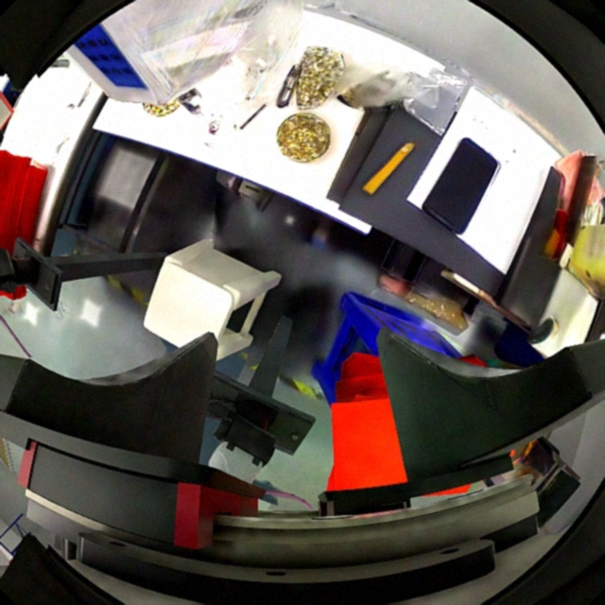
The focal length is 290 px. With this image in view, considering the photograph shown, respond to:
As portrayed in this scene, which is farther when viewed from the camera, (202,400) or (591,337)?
(591,337)

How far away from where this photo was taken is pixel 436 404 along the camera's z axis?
84 mm

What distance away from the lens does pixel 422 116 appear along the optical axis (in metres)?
0.373

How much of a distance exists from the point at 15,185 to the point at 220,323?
71.4 centimetres

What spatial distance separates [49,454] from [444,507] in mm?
54

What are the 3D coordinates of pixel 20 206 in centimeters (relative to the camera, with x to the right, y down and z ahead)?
(-73.7, -25.1, 45.8)

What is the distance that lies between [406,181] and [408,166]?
27 millimetres

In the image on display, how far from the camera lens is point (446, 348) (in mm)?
904

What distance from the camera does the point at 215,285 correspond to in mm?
783

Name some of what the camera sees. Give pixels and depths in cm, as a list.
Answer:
- crumpled clear plastic bag (440, 94): 35.9 cm
- white paper sheet (513, 203): 39.9 cm

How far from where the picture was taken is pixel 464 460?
6.4 cm

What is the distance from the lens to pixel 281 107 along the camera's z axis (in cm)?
40.3

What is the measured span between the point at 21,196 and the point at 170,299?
1.800ft

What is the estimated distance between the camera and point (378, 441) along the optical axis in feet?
1.631

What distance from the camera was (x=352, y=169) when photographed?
416 mm

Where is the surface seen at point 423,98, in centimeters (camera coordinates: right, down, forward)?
(20.2, -33.9, 36.4)

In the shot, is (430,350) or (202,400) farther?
(202,400)

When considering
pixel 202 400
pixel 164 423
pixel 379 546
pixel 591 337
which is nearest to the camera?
pixel 379 546
